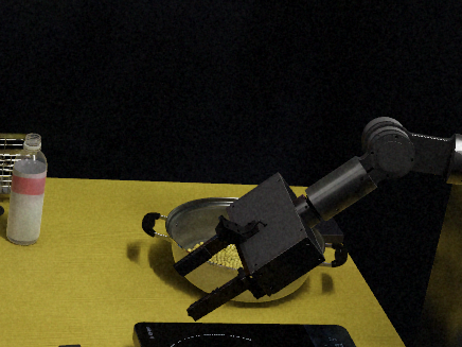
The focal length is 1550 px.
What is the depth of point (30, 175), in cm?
268.4
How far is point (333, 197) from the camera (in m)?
1.90
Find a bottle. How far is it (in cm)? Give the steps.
Pixel: (25, 227)
Endpoints: (21, 244), (33, 133)
Apparent size = √((33 − 21)² + (244 − 133)²) = 112 px
True size ≈ 19.9 cm
Depth = focal length × true size / apparent size = 1550 × 19.9 / 112 = 275.4 cm
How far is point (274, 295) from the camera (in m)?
2.64
